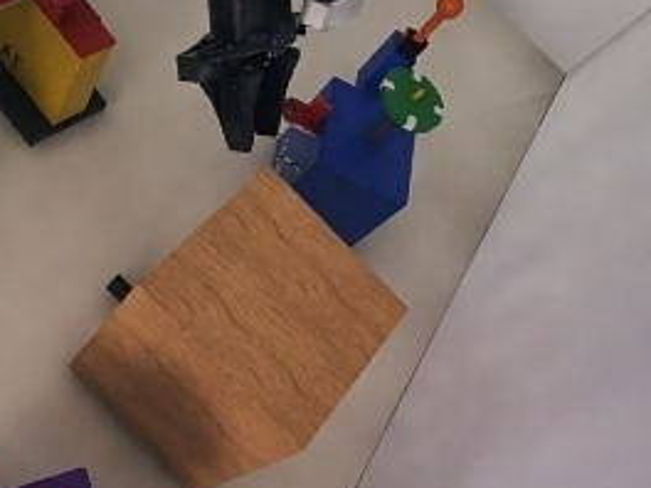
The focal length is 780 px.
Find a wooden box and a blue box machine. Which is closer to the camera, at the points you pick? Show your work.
Wooden box: pixel (220, 331), depth ≈ 52.0 cm
Blue box machine: pixel (368, 144), depth ≈ 74.4 cm
Depths: 52.0 < 74.4
Answer: wooden box
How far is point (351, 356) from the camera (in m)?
0.556
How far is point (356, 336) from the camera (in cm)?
56.4
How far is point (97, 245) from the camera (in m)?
0.719
